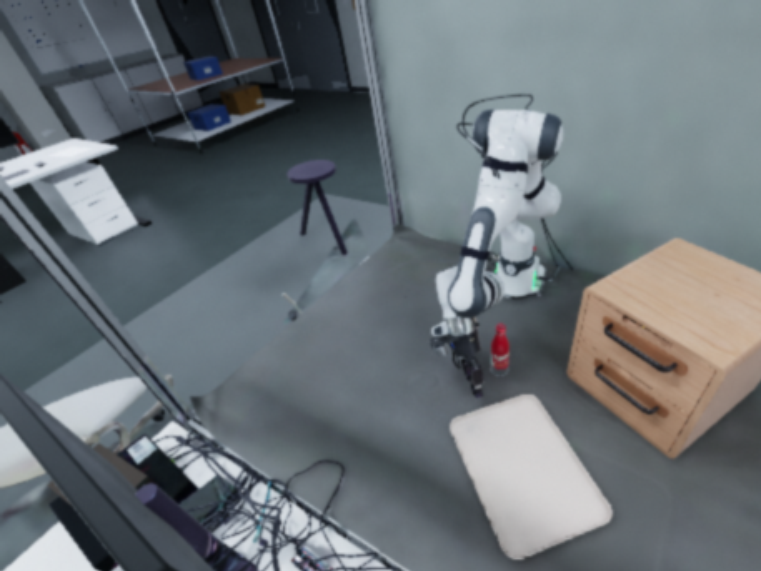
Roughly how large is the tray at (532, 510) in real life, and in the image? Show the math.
Actual size ≈ 37.7 cm
Edges: (501, 401), (562, 542)
Size in pixels = √((562 − 501)² + (542 − 401)²) = 154 px
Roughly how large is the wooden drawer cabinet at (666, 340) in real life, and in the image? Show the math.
Actual size ≈ 47.4 cm
Edges: (611, 410), (732, 260)
Size in pixels = √((732 − 611)² + (410 − 260)²) = 193 px
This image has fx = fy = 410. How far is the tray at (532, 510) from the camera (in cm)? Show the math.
Depth = focal length × actual size / size in pixels = 410 × 37.7 / 154 = 100.4 cm
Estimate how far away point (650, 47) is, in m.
1.072
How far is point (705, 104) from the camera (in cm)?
108.3
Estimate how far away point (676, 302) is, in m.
0.925
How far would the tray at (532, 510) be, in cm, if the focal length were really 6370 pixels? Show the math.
Depth = focal length × actual size / size in pixels = 6370 × 37.7 / 154 = 1559.4 cm
